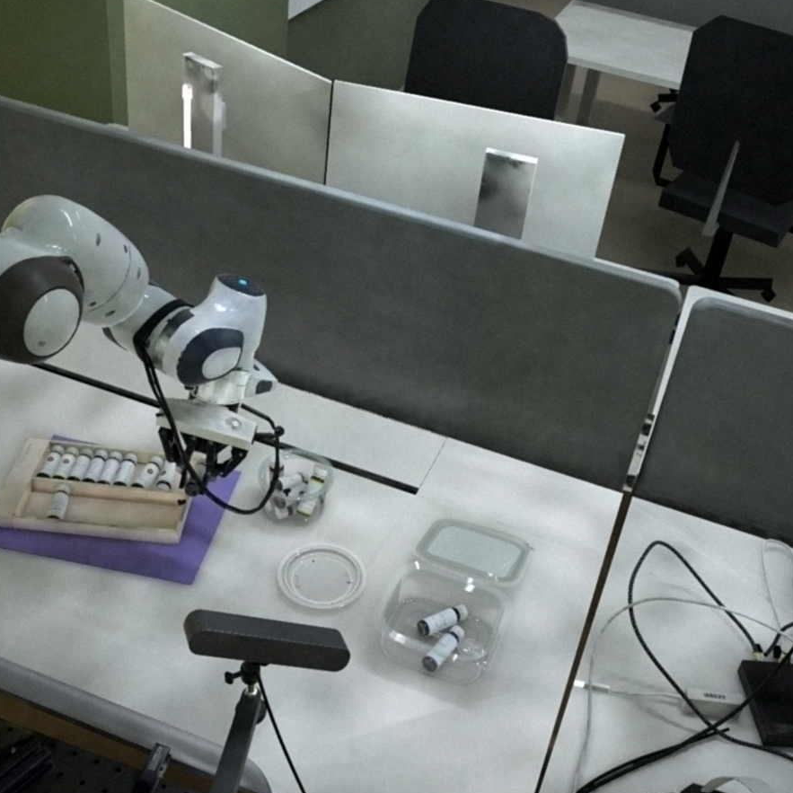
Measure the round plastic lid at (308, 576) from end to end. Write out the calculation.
Actual span ~ 13.4 cm
Edge pixels: (277, 576), (366, 576)
Span in the image = 366 - 277 = 89 px
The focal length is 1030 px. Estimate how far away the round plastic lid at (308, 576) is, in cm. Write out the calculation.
Distance from the camera = focal length * actual span / span in the image = 1030 * 13.4 / 89 = 155.1 cm
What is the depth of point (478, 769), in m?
1.352
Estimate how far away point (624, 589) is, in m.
1.651
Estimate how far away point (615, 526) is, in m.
2.828
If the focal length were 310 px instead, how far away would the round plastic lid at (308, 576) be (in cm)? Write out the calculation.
Distance from the camera = focal length * actual span / span in the image = 310 * 13.4 / 89 = 46.7 cm
